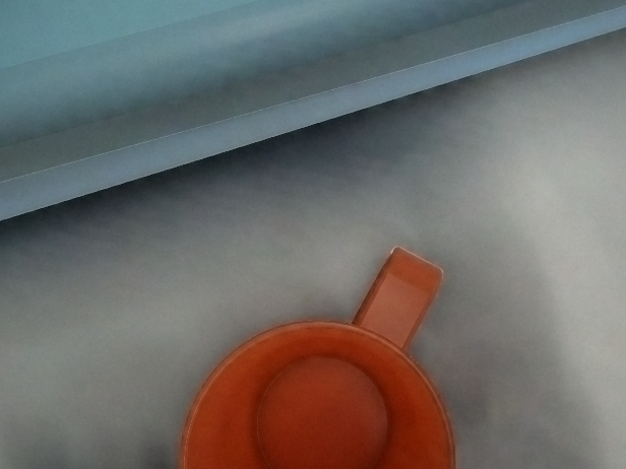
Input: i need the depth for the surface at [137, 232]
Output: From where the picture was taken, the surface at [137, 232] is about 15.3 centimetres away.
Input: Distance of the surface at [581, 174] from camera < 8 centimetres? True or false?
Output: False
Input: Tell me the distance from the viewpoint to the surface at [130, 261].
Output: The distance from the camera to the surface at [130, 261] is 15.2 centimetres.
